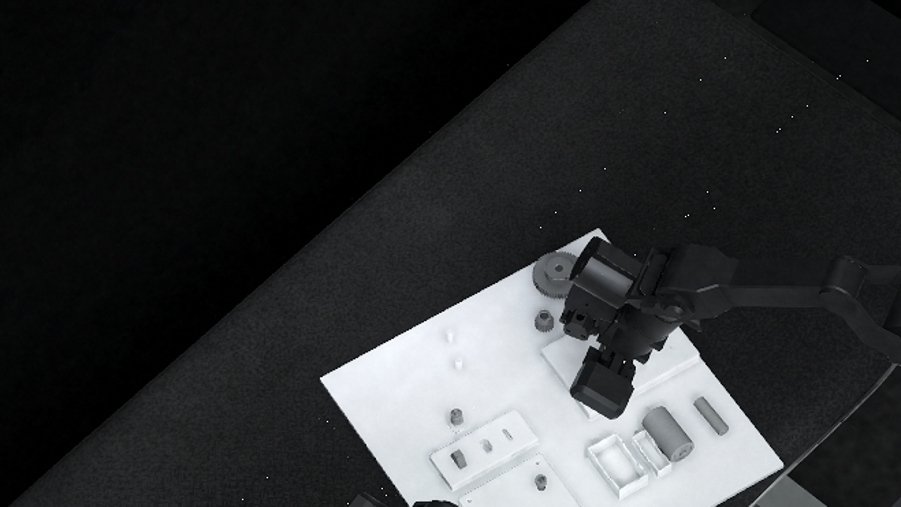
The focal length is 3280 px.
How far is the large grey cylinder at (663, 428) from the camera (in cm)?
366.9
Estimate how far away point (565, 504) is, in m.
3.668
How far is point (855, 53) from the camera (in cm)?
494.6
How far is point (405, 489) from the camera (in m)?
3.701
